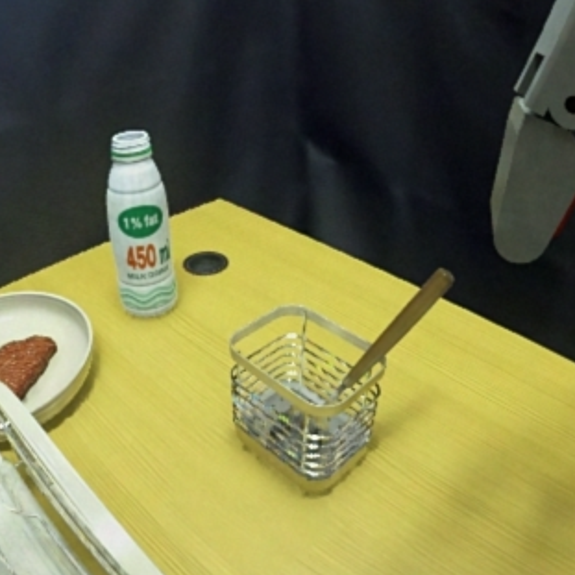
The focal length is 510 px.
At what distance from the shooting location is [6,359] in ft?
1.50

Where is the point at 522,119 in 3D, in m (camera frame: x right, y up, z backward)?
(0.073, 0.053, -0.141)

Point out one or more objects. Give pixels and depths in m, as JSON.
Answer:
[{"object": "white dish rack", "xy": [111, 540], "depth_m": 0.197}, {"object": "wire basket", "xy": [318, 477], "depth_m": 0.367}]

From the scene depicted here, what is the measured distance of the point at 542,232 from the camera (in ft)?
0.51

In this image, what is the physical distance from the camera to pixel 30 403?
42.6 cm

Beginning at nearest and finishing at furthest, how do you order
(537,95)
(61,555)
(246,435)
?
(537,95)
(61,555)
(246,435)

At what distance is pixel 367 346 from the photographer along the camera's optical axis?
1.198ft

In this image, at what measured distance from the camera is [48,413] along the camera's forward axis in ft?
1.30

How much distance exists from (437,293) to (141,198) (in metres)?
0.30

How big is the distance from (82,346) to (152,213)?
0.506ft

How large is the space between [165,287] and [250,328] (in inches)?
7.70

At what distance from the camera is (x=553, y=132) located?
5.44 inches

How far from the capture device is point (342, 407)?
12.44 inches

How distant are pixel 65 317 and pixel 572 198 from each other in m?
0.51

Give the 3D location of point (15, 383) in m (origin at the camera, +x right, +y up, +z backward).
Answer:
(-0.256, -0.089, -0.427)

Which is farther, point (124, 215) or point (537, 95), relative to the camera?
point (124, 215)

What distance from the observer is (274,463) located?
14.89 inches

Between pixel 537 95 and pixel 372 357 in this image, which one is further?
pixel 372 357
